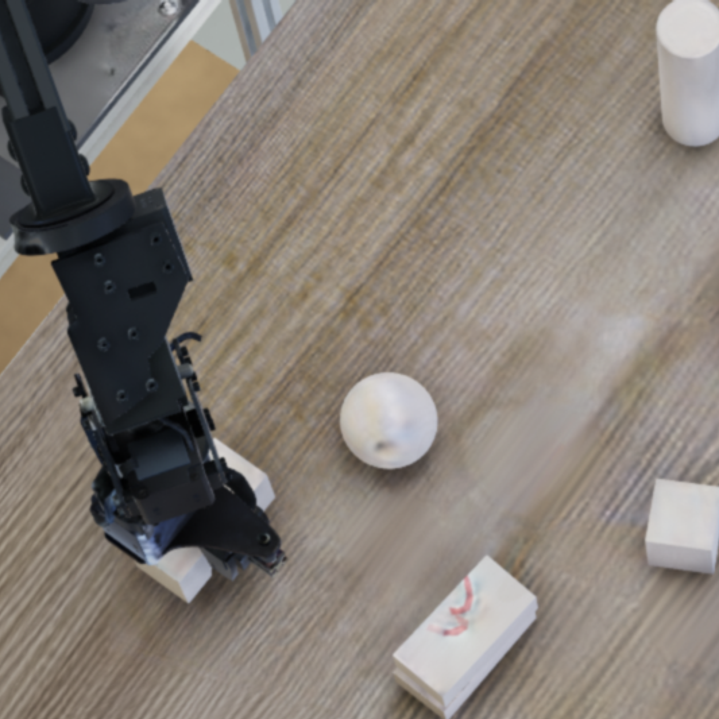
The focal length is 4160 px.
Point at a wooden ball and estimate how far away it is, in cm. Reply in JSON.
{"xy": [402, 428], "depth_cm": 179.7}
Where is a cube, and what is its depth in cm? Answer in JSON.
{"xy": [698, 510], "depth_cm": 178.1}
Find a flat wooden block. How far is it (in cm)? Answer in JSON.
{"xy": [409, 683], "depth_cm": 177.9}
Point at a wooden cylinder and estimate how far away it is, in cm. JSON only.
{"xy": [689, 104], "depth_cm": 183.3}
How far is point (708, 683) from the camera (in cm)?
178.4
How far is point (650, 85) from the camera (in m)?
1.887
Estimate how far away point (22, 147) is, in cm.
159.8
